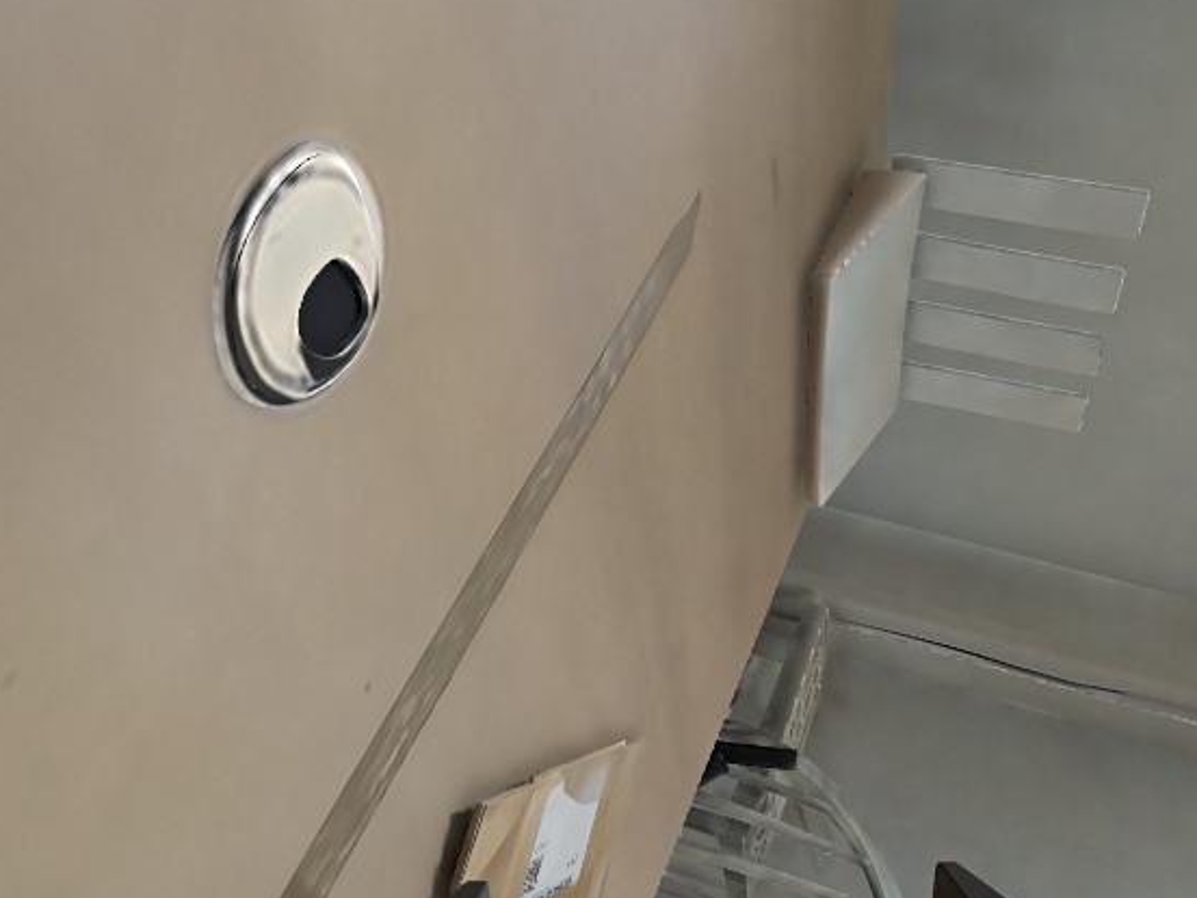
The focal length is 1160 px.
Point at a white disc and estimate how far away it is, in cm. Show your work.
Position in the image: (293, 219)
Edges: (304, 160), (304, 393)
Apparent span = 393 - 160 = 233 px
Actual span ≈ 5.2 cm
Depth = focal length * actual span / apparent span = 1160 * 5.2 / 233 = 25.9 cm
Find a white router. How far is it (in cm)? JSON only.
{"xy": [853, 371], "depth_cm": 83.7}
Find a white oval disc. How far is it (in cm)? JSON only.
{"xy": [226, 260], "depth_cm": 23.4}
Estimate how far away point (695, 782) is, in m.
0.804
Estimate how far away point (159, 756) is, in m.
0.255
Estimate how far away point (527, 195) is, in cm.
35.3
